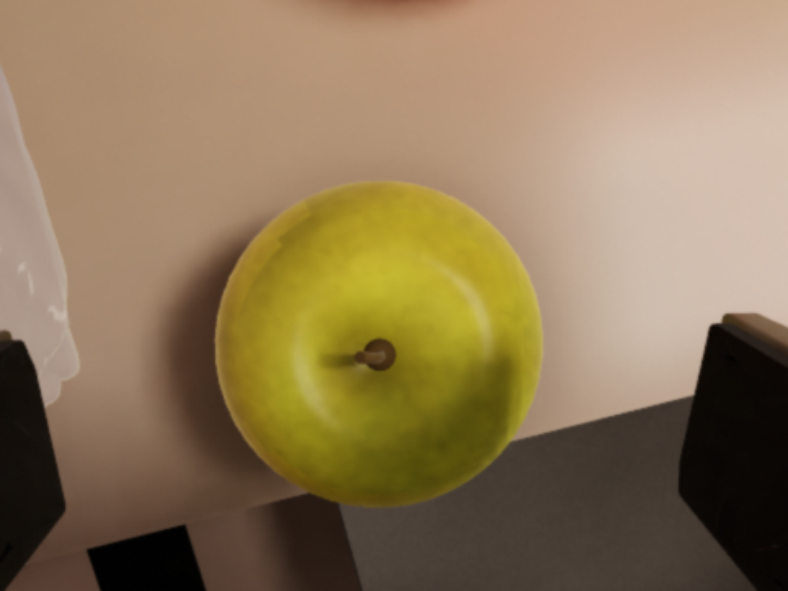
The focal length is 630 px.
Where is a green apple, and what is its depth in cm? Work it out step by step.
Position in the image: (356, 309)
Endpoints: (215, 344), (542, 344)
Apparent size = 542 - 215 = 327 px
Real size ≈ 6.0 cm
Distance from the camera = focal length × real size / apparent size = 630 × 6.0 / 327 = 11.6 cm
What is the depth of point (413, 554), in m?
0.656
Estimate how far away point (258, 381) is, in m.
0.110
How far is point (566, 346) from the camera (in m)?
0.165
